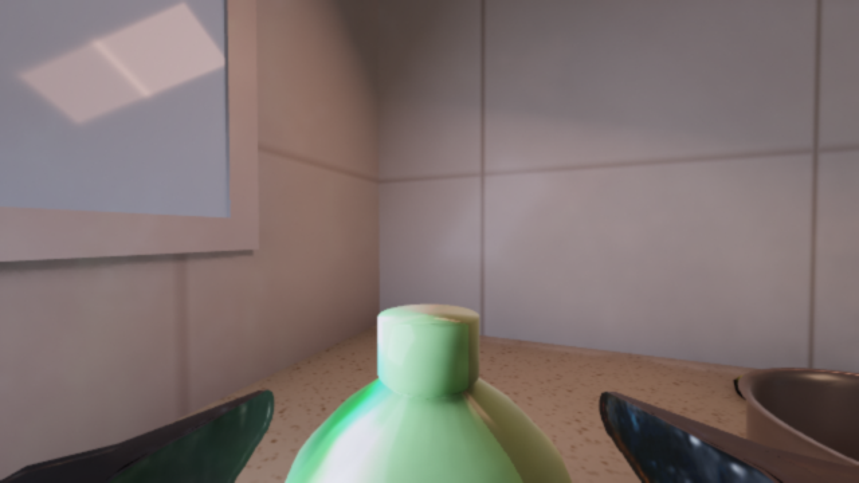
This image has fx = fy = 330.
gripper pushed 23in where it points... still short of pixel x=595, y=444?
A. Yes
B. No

B

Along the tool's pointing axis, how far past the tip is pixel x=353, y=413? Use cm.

2.1cm

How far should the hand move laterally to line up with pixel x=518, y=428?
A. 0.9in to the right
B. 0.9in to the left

A

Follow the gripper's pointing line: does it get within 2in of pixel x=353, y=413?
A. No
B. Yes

B

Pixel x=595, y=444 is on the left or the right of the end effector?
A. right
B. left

A

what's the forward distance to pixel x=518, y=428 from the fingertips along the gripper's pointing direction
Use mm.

19mm

